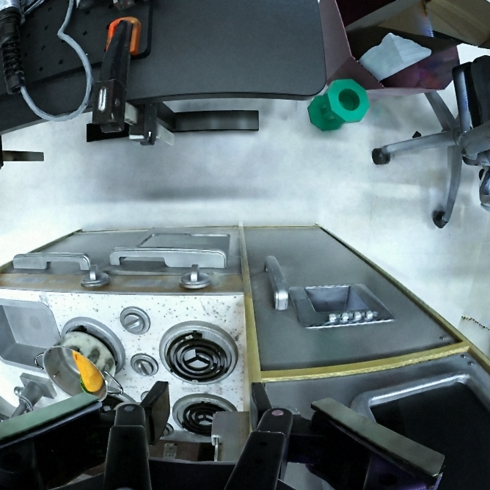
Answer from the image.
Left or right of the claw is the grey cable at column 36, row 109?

Compared with the jaws, the grey cable at column 36, row 109 is off to the left.

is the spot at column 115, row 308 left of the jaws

Yes.

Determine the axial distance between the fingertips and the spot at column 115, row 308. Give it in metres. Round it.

To be level with the spot at column 115, row 308, the gripper must still advance 0.29 m.

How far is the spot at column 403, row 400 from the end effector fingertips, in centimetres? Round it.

The Euclidean distance from the gripper fingertips to the spot at column 403, row 400 is 18 cm.

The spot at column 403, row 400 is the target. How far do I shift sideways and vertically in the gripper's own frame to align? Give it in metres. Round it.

The in-plane displacement from the gripper axis to the spot at column 403, row 400 amounts to 0.16 m right and 0.05 m down.

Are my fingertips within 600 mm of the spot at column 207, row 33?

Yes.

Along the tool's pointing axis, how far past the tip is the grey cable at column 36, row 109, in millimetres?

The fingertips would draw even with the grey cable at column 36, row 109 after a forward move of 24 mm.

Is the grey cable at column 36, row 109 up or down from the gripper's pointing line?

For pointing at the grey cable at column 36, row 109, the required vertical shift in the tool frame is up.

